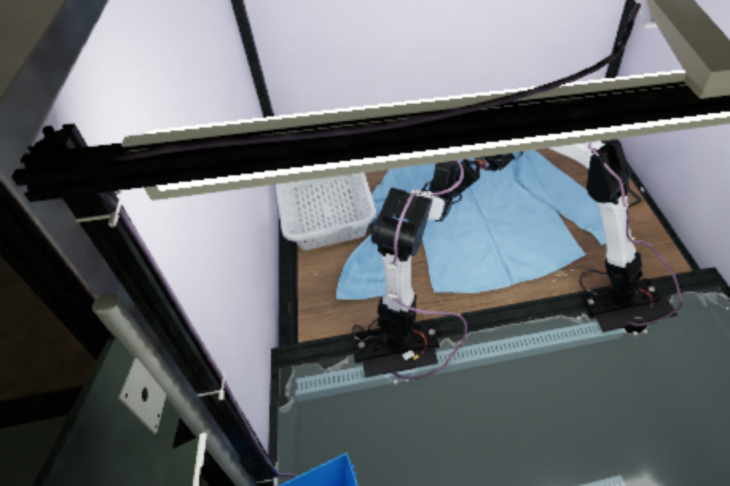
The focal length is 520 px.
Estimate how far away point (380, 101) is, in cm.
177.5
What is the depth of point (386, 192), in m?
1.689
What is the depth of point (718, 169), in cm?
143.1
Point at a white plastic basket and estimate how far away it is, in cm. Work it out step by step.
Pixel: (356, 230)
Edges: (280, 218), (374, 205)
Span in pixels = √((374 - 280)² + (218 - 205)²) = 95 px
True span ≈ 26.7 cm
Depth = focal length · true span / span in pixels = 520 · 26.7 / 95 = 146.1 cm
